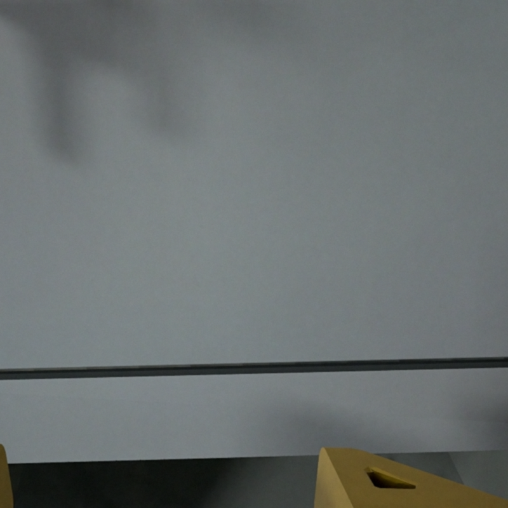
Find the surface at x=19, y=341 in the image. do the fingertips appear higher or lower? Lower.
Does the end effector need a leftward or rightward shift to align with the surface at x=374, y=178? right
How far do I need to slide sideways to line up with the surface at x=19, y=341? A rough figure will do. 4 cm to the left.
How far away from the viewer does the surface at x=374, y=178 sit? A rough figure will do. Roughly 15 cm.
